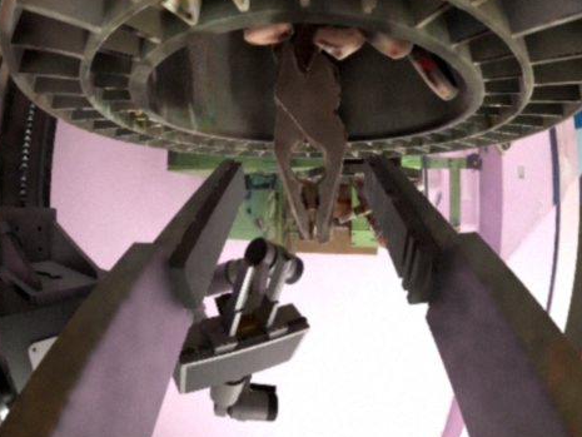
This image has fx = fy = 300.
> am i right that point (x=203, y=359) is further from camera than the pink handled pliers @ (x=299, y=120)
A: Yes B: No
A
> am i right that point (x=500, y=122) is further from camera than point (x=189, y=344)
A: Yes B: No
B
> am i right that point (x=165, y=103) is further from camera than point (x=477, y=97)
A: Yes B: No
A
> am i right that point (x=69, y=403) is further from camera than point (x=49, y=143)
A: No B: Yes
A
